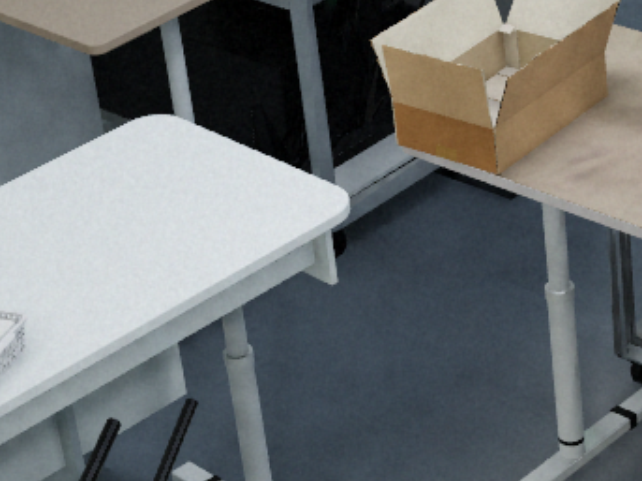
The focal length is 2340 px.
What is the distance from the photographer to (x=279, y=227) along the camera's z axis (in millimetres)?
4290

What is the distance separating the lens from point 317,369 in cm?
542.9

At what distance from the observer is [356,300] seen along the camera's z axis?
5.667 m

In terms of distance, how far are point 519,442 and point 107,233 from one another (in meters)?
1.201

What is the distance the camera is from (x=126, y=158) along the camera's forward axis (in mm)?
4592

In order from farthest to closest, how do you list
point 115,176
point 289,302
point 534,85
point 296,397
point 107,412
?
point 289,302 → point 296,397 → point 107,412 → point 115,176 → point 534,85

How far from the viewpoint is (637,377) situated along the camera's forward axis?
16.954ft

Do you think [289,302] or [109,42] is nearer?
[109,42]

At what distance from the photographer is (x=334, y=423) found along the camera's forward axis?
5235 millimetres

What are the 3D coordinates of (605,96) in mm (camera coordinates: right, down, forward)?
(546, -276, 4476)

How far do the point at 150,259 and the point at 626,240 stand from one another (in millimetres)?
1223

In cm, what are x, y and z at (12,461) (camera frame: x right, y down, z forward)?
(-61.5, 44.0, 469.9)

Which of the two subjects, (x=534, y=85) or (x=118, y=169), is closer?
(x=534, y=85)

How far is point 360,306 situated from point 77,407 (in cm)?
106.4

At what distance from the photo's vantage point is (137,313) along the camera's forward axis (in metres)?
4.092

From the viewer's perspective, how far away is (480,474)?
5.011 m

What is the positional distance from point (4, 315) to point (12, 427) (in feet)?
0.635
